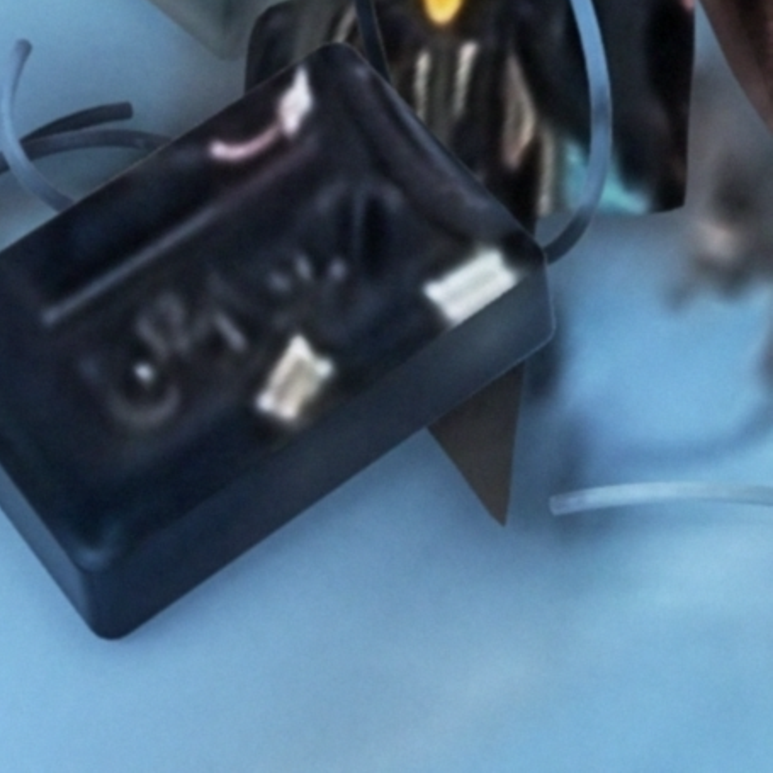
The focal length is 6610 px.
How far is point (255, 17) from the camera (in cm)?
142.3
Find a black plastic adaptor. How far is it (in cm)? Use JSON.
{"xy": [364, 242], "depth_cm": 132.8}
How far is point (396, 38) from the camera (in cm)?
140.2
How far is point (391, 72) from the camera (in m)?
1.395
